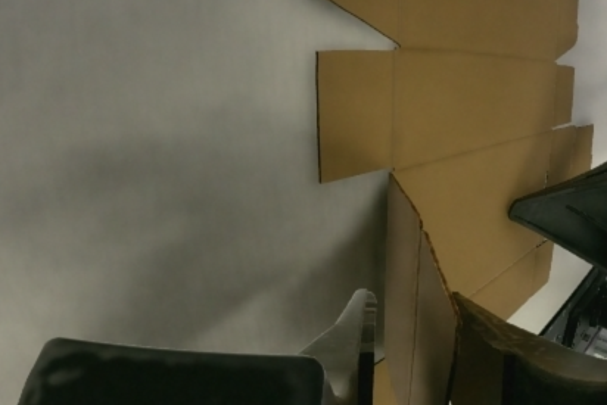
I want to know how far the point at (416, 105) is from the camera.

6.9 in

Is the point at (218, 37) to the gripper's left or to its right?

Left

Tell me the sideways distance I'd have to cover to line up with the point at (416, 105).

Right: 0.3 in

